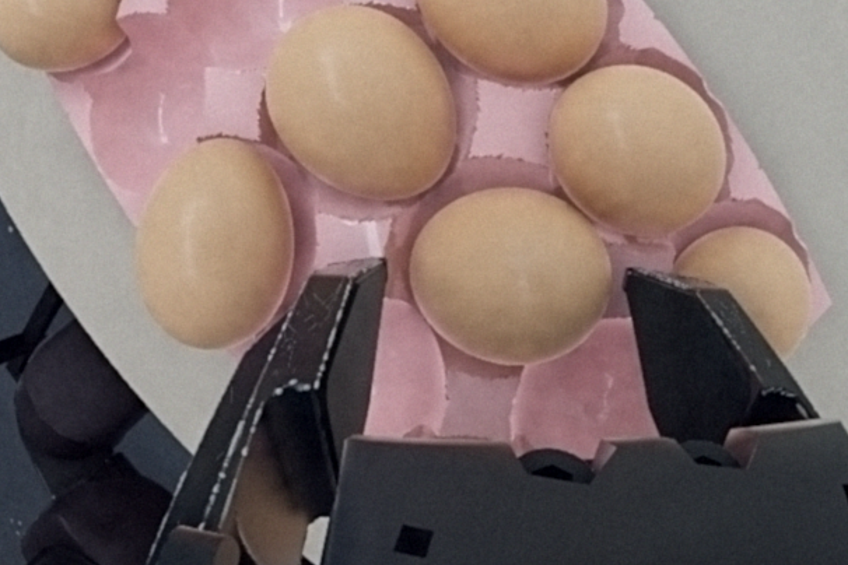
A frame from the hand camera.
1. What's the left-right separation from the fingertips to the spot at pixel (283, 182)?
60 millimeters to the left
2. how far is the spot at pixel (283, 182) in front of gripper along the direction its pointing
33 millimeters
